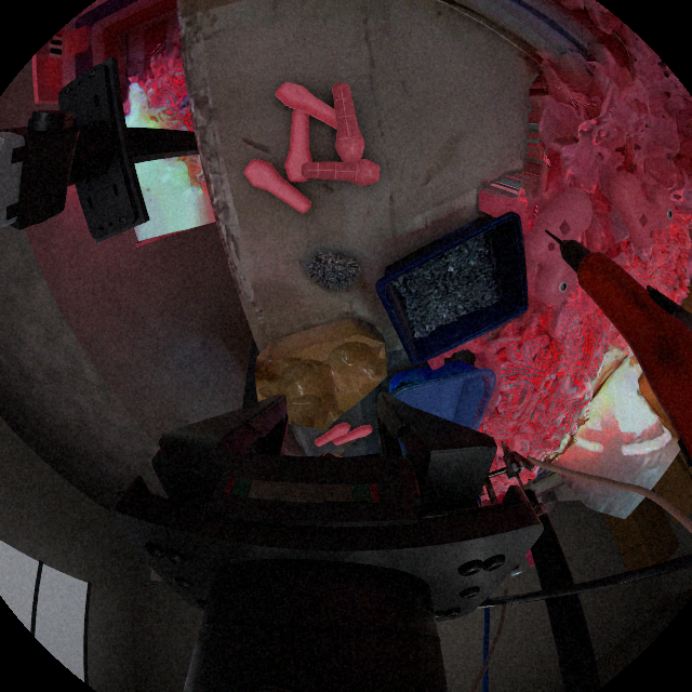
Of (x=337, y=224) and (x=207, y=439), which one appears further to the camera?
(x=337, y=224)

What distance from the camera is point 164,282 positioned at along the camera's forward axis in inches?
38.71

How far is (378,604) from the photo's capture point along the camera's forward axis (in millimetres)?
39

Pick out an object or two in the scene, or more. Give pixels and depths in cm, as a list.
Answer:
- dark blue screw box (509, 254): 31.4 cm
- tan tray (344, 362): 41.0 cm

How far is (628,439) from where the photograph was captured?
0.506 meters

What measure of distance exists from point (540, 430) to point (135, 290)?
141.9cm

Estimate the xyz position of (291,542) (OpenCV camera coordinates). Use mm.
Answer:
(-10, 37, 46)

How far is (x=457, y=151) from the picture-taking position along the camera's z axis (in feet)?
0.870

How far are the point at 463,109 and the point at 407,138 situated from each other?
80 millimetres

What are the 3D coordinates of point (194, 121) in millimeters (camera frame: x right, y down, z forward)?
(-153, -226, 207)

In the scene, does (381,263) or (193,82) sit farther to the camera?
(381,263)

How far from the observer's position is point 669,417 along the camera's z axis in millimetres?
73

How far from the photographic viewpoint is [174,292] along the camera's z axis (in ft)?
3.336

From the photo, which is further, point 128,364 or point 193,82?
point 128,364

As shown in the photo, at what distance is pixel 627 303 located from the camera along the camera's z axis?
101 mm

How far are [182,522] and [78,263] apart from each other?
138.8cm

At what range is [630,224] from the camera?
244 mm

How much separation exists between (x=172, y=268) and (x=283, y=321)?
86.3 cm
